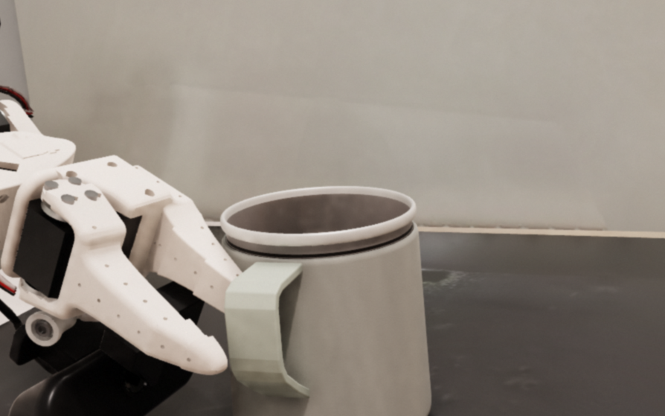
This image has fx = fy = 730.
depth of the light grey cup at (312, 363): 29.4 cm
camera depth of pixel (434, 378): 37.0 cm
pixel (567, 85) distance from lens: 58.2 cm
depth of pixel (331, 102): 64.6 cm
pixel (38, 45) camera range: 72.3 cm
